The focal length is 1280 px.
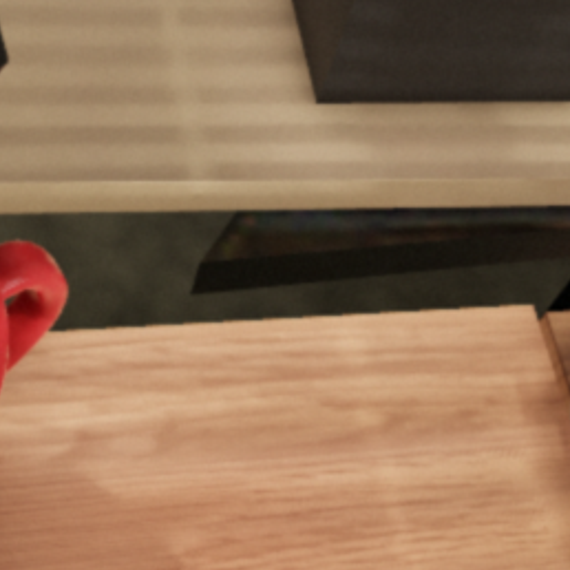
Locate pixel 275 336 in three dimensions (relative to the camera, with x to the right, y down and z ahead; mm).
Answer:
(-3, 16, 394)

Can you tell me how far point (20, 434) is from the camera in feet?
1.182

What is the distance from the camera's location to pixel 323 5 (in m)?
0.605

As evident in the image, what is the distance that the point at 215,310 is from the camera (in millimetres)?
1461

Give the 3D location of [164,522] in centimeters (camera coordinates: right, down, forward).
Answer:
(-3.3, 6.5, 35.6)

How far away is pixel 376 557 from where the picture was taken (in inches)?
14.34

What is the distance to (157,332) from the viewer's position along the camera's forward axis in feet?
1.266

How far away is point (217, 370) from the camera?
384 mm

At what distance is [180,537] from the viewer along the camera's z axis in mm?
355

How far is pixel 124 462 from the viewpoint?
0.363 meters

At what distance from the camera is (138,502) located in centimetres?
35.7
